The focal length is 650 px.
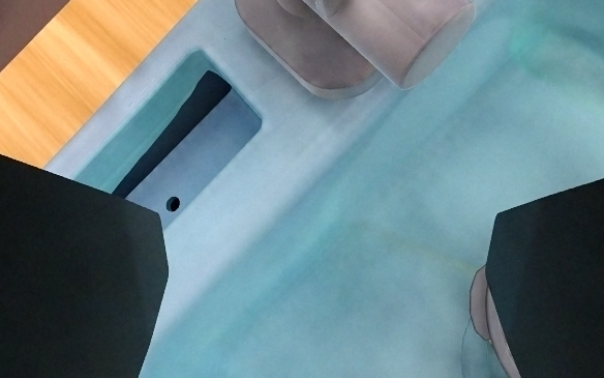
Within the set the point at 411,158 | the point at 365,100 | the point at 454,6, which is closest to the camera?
the point at 454,6

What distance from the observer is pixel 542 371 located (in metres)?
0.075

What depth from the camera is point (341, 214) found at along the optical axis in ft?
0.751

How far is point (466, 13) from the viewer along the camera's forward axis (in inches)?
5.67

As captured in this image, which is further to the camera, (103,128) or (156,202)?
(156,202)

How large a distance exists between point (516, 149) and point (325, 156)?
83mm

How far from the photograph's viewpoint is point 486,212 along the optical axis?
23.5cm

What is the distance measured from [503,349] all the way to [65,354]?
5.43 inches

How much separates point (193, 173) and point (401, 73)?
0.117 m

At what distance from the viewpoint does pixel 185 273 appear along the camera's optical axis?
19.6 centimetres

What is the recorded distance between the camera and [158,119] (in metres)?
0.222

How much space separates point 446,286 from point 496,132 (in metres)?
0.060

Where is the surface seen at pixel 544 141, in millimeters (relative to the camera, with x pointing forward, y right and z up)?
(234, 88, 17)

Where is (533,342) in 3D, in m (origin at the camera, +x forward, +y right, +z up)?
(0.077, 0.028, -0.018)

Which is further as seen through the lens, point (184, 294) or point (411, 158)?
point (411, 158)

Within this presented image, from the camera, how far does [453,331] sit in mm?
232

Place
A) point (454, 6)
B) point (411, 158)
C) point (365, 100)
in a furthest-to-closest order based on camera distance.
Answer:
point (411, 158) > point (365, 100) > point (454, 6)

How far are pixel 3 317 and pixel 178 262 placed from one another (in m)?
0.149

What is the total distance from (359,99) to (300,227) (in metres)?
0.047

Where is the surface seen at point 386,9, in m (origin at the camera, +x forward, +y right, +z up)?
(0.141, 0.018, 0.039)

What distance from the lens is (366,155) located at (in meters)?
0.209

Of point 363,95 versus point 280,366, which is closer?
point 363,95

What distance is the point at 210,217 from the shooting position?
0.197 metres
